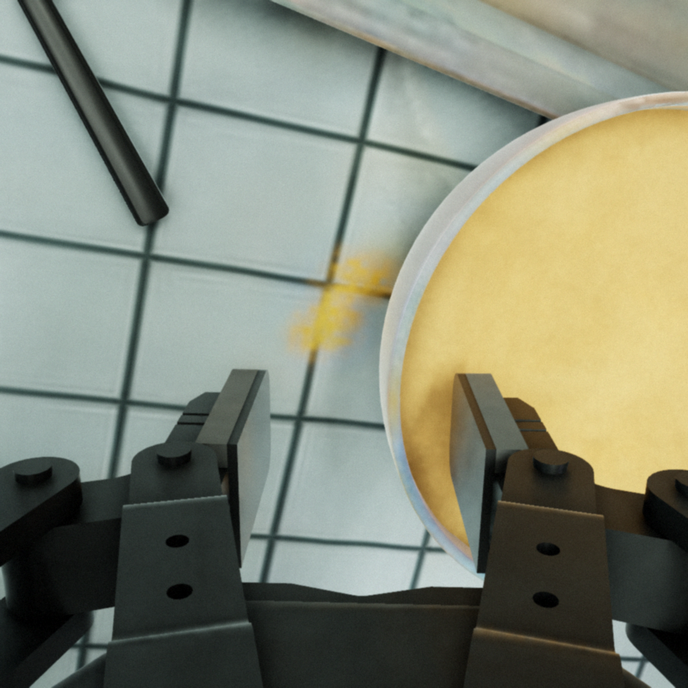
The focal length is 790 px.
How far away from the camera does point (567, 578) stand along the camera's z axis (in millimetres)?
79

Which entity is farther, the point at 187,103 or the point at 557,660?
the point at 187,103

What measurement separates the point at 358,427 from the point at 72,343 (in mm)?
80

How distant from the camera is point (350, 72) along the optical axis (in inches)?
7.63

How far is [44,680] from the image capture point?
22.4 cm

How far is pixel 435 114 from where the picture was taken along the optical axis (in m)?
0.201

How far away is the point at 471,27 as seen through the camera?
18.1cm

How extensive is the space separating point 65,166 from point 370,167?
74 mm

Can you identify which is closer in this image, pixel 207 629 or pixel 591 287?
pixel 207 629

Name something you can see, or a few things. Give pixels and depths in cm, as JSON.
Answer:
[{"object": "black spoon", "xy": [131, 170], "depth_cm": 18.3}]

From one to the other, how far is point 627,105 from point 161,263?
0.112 m

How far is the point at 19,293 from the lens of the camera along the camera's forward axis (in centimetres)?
19.0

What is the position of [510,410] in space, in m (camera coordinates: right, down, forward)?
(0.031, 0.012, 0.145)

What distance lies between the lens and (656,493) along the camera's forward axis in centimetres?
10.6

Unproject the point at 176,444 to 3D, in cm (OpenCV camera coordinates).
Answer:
(-2.4, 1.5, 11.5)

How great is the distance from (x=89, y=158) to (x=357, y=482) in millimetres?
114

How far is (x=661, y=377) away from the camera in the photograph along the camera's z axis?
0.186 metres
